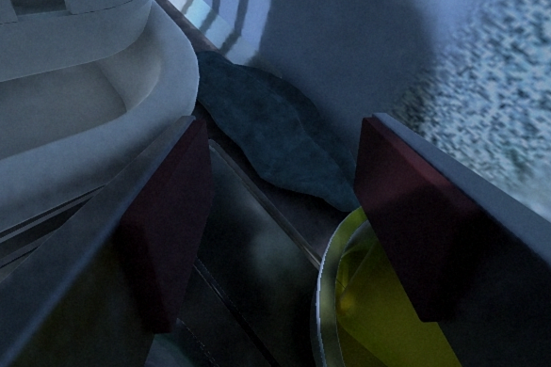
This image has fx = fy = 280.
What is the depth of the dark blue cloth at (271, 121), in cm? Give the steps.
Physical span ~ 11.4 cm
Opposite edges: (212, 50), (346, 211)
Apparent span = sqrt((346 - 212)**2 + (211 - 50)**2) = 209 px
Distance from the camera = focal length * physical span / apparent span = 280 * 11.4 / 209 = 15.3 cm
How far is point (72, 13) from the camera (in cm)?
6.3
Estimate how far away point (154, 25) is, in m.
0.090
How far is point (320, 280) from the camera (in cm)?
8.1
